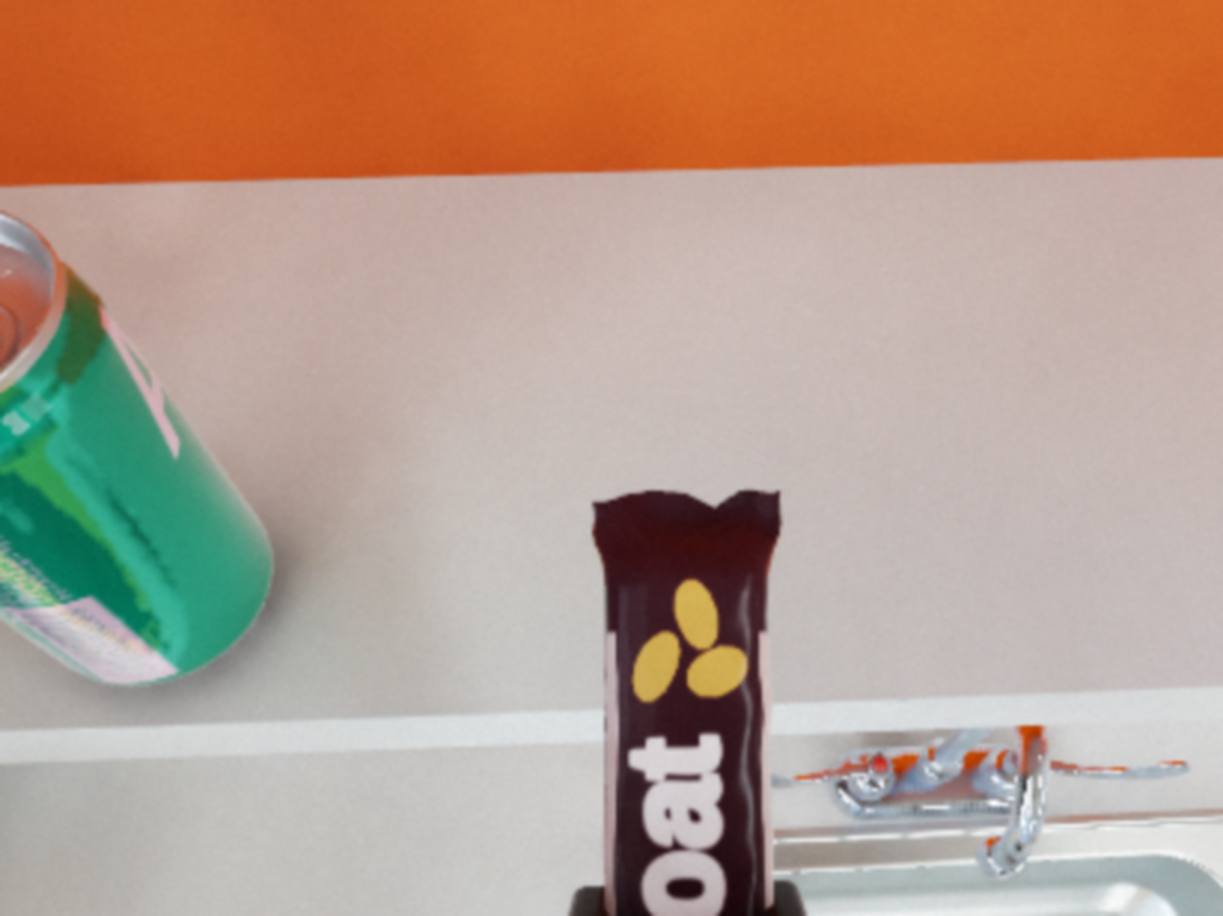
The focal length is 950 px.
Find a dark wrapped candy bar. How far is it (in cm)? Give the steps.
Position in the image: (685, 831)
Endpoints: (604, 865), (773, 865)
Span in pixels = 773 - 604 = 169 px
Real span ~ 2.4 cm
Distance from the camera = focal length * real span / span in pixels = 950 * 2.4 / 169 = 13.5 cm
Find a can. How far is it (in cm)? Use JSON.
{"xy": [90, 456], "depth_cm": 17.3}
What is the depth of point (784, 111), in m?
0.313
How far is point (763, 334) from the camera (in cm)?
29.5
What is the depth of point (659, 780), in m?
0.135
